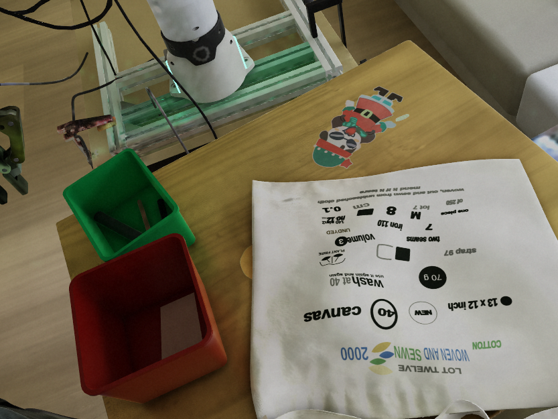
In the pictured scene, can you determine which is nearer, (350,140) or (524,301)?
(524,301)

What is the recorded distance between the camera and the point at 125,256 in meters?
0.544

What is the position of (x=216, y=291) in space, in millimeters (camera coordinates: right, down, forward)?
(-75, 98, 606)

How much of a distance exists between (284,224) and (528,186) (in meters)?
0.296

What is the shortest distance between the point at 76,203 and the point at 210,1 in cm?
46.4

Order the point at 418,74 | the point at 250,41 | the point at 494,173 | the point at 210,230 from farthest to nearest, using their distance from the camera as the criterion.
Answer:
the point at 250,41 > the point at 418,74 > the point at 210,230 > the point at 494,173

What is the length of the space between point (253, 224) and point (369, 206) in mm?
146

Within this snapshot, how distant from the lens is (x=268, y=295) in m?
0.583

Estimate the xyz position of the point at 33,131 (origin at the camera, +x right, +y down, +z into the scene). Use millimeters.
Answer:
(-1131, -358, 2362)

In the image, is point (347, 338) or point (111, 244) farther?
point (111, 244)

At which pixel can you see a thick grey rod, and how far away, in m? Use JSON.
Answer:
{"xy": [115, 224], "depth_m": 0.674}

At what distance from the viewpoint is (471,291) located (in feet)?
1.736

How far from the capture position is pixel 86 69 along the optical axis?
4.165 feet

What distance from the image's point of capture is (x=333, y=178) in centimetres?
66.2

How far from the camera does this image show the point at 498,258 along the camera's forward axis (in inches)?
21.27

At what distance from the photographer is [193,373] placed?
52.7 centimetres

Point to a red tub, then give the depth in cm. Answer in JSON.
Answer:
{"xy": [99, 313], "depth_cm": 56.3}

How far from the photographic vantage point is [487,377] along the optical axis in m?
0.471

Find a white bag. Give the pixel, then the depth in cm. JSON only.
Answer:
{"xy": [356, 268], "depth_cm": 56.4}

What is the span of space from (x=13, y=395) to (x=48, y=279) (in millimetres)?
406
